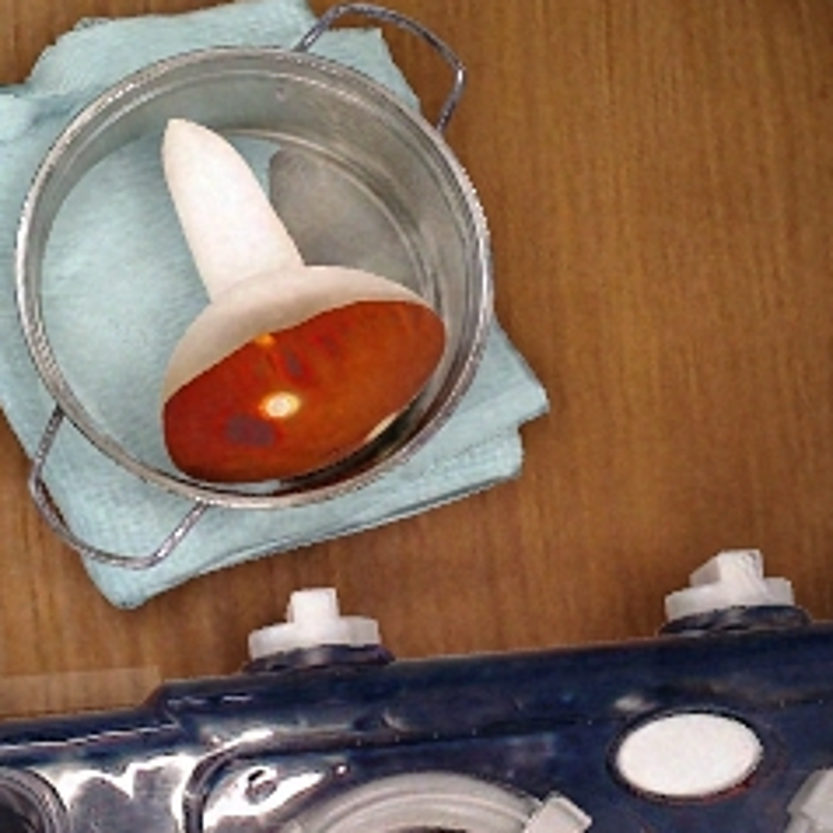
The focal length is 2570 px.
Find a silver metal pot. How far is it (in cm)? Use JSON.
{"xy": [341, 166], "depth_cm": 57.8}
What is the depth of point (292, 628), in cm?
53.1
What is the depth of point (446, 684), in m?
0.526
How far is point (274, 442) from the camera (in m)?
0.530
